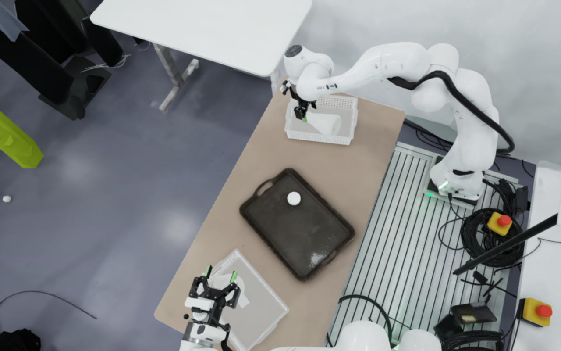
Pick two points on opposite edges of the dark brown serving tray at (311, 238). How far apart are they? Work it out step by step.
Physical size ~ 28.9 cm
Opposite edges: (270, 248), (322, 197)
Size in the image = sqrt((322 - 270)**2 + (248 - 197)**2) = 73 px
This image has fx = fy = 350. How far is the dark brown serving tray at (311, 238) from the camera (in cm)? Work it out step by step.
Distance from the camera = focal length * physical size / size in the image = 350 * 28.9 / 73 = 138.6 cm
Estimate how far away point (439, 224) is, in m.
1.478
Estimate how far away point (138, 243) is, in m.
2.334
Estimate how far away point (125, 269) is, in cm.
226.7
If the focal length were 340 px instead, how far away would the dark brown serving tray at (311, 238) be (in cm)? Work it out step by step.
Distance from the camera = focal length * physical size / size in the image = 340 * 28.9 / 73 = 134.6 cm
